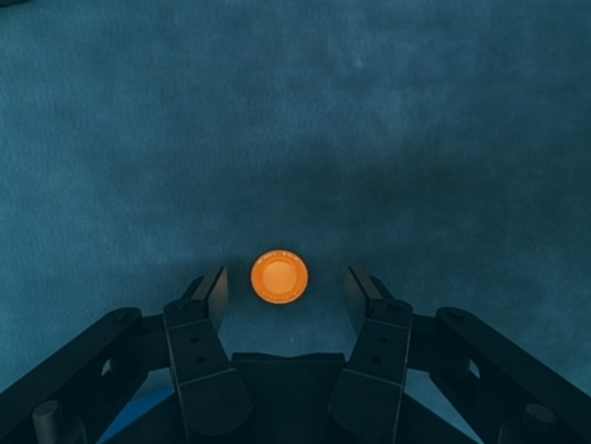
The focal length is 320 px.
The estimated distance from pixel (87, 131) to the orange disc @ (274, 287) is 123 millimetres.
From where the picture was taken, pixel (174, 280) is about 172 millimetres away.
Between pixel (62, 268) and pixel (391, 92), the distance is 196 millimetres.
